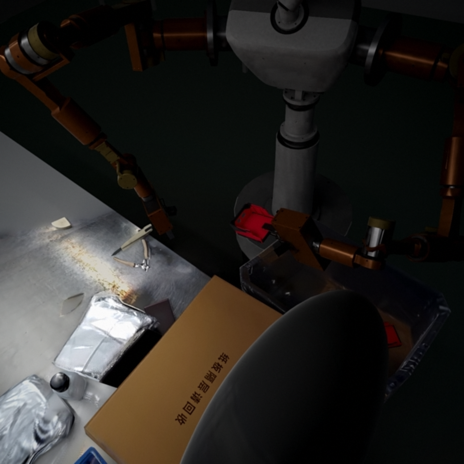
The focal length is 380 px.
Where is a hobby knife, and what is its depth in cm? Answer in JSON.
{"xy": [146, 231], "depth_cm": 128.4}
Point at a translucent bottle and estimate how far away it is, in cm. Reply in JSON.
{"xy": [77, 387], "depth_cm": 92.7}
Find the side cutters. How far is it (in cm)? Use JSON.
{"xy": [147, 257], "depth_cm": 121.7}
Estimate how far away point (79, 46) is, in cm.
84.6
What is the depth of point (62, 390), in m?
0.900
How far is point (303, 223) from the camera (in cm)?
79.1
